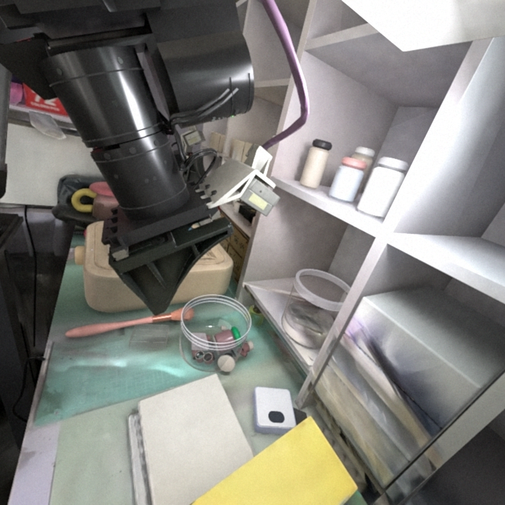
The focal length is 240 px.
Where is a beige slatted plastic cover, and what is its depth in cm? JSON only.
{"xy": [105, 290], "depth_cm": 38.2}
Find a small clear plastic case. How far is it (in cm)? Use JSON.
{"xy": [139, 333], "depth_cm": 37.2}
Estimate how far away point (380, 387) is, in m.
0.240
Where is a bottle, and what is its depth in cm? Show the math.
Location: (351, 171)
Opposite edges: (335, 175), (360, 184)
Size in the image = sqrt((360 - 335)^2 + (184 - 175)^2) = 27 px
Physical size ≈ 3.5 cm
Distance = focal length * physical size / size in the image = 240 * 3.5 / 27 = 31.1 cm
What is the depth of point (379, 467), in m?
0.242
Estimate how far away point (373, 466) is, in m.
0.248
